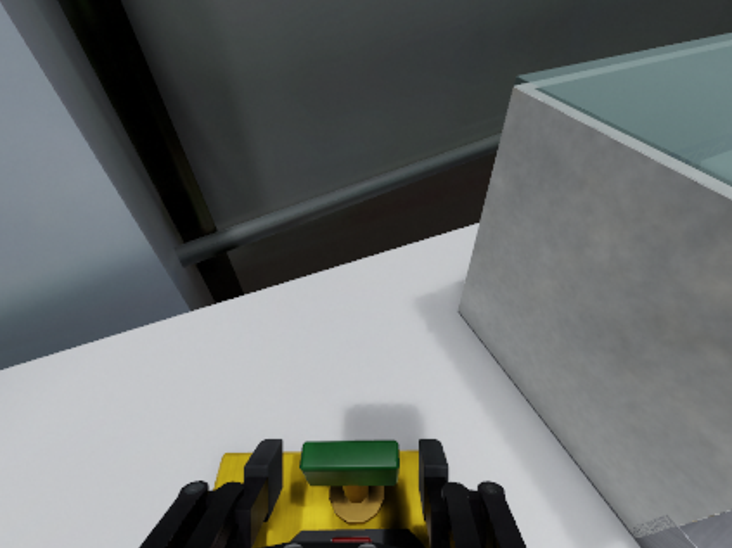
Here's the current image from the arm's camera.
What's the camera's distance to the green block handle seen at (353, 488)?
[a] 0.141 m [b] 0.095 m
=> a
distance the surface at (699, 272) and the green block handle seen at (353, 488)
[a] 0.139 m [b] 0.661 m [c] 0.393 m [d] 0.233 m
=> a
Not the pixel distance, the real one: how far is the surface at (514, 503) from the surface at (405, 294)?
[a] 0.068 m [b] 0.146 m [c] 0.032 m
=> b
Estimate the real-world distance between the surface at (544, 227) and the surface at (552, 351).
[a] 0.067 m [b] 0.140 m
=> a
quick q: the surface at (552, 351) under 0.4 m from the cam?
[a] No [b] Yes
=> b
How far from the camera would you say the surface at (514, 232) is?
[a] 0.180 m [b] 0.041 m [c] 0.086 m
=> a
please estimate depth for the surface at (544, 227)
[a] 0.161 m [b] 0.082 m [c] 0.314 m
=> a
I want to know how far the surface at (166, 452) is from the camera.
[a] 0.213 m [b] 0.463 m
=> a
